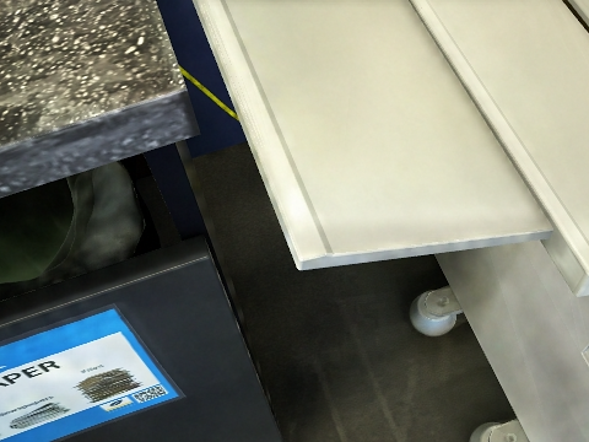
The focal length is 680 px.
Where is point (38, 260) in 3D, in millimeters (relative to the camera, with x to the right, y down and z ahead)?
(-397, 62, 1046)

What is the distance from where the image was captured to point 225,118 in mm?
1299

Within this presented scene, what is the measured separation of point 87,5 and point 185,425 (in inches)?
21.13

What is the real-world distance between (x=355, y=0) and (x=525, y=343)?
28.40 inches

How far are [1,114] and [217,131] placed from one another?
3.361ft

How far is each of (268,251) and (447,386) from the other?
393mm

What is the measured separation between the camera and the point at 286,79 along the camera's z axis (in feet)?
0.746

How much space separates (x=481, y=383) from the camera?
109.4cm

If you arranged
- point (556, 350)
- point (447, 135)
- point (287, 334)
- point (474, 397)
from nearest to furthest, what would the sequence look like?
point (447, 135), point (556, 350), point (474, 397), point (287, 334)

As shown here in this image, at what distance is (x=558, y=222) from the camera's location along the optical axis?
0.225m

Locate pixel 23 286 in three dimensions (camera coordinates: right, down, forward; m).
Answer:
(-0.203, 0.049, 0.506)

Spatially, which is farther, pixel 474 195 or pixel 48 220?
pixel 48 220

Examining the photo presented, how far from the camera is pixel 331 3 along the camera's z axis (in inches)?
10.43

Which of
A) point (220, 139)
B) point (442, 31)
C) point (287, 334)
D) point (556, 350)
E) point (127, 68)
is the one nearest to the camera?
point (442, 31)

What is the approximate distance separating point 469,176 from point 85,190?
396 millimetres

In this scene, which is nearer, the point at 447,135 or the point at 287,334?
the point at 447,135

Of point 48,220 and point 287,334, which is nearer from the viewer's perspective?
point 48,220

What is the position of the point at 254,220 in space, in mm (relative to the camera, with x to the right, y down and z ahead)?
(-76, -1, 1285)

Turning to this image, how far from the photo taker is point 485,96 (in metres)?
0.255

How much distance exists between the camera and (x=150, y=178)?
135.4 cm

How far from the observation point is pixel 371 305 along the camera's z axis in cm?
117.8

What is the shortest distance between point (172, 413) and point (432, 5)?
1.793ft

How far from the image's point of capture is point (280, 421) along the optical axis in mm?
1085
